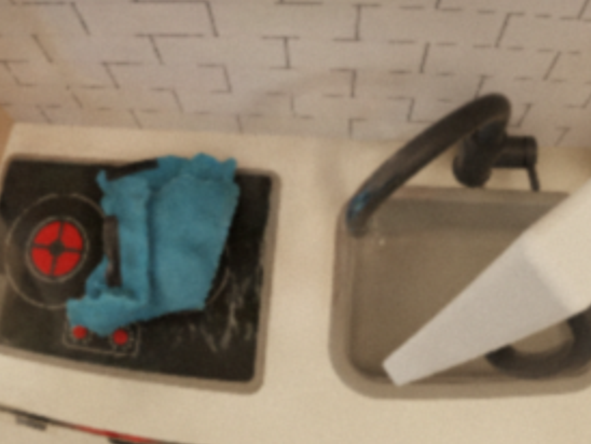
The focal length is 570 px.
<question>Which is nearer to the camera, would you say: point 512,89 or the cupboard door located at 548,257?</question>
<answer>cupboard door located at 548,257</answer>
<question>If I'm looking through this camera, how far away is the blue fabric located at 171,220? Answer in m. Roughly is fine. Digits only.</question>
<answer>0.45</answer>
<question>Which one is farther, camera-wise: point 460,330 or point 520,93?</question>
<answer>point 520,93</answer>
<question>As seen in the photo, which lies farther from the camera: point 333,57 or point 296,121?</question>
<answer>point 296,121</answer>
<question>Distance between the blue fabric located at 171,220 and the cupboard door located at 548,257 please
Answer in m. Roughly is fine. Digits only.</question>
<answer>0.43</answer>
